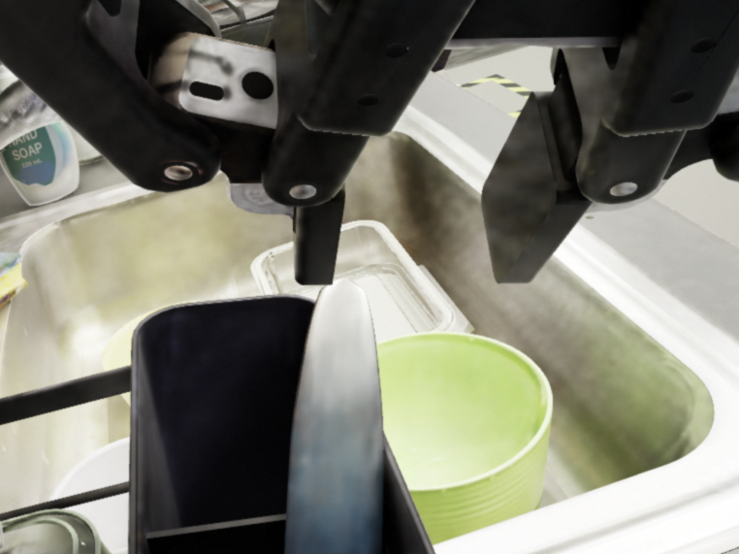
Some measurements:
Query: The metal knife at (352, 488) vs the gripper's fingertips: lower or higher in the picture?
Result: Lower
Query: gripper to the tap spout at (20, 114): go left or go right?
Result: Left
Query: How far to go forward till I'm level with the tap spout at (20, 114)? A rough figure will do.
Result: Approx. 18 centimeters
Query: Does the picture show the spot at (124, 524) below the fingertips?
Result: Yep
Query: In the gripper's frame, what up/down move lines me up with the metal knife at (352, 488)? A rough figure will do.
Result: 4 centimeters down
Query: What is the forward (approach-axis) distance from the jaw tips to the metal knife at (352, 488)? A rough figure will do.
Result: Approx. 3 centimeters
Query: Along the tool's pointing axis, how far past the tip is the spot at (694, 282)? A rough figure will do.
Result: Approx. 27 centimeters
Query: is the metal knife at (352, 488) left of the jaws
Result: Yep
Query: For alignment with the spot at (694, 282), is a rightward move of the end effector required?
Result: Yep
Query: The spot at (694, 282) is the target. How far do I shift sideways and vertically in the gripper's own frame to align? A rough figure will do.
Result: 21 centimeters right, then 11 centimeters up
